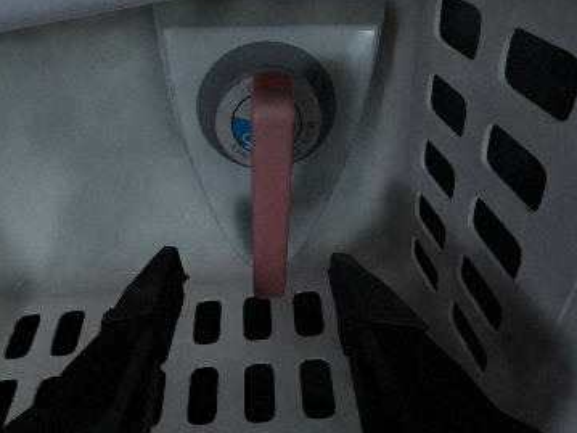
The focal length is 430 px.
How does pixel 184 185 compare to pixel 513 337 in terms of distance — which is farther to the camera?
pixel 184 185

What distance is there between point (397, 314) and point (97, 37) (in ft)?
0.46

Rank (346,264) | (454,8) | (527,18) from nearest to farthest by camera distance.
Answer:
1. (527,18)
2. (346,264)
3. (454,8)

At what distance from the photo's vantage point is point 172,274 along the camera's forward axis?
0.13m

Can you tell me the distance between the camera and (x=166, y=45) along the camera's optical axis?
0.13 metres

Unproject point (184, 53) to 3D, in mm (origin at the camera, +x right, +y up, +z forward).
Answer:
(-34, 51, 132)

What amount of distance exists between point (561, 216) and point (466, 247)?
0.163 ft

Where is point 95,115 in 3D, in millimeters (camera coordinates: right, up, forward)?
(-81, 42, 170)

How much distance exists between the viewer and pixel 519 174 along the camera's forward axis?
0.21 meters

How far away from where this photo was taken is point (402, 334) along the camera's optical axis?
0.11 meters

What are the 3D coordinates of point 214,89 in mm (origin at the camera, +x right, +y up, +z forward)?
(-25, 42, 140)

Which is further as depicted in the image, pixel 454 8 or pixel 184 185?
pixel 184 185

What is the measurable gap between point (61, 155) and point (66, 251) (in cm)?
6.4

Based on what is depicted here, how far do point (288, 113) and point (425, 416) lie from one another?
0.07 metres

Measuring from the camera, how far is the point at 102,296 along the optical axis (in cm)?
22.8

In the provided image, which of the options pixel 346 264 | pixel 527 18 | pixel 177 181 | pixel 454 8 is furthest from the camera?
pixel 177 181

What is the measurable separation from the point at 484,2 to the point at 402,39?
4.7 centimetres

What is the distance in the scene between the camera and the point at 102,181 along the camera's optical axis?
0.19 metres

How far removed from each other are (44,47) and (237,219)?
0.10 m

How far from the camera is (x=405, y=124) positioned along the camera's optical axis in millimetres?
178

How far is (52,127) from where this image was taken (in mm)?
173

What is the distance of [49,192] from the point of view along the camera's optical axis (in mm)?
195

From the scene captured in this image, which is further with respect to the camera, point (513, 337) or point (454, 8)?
point (454, 8)
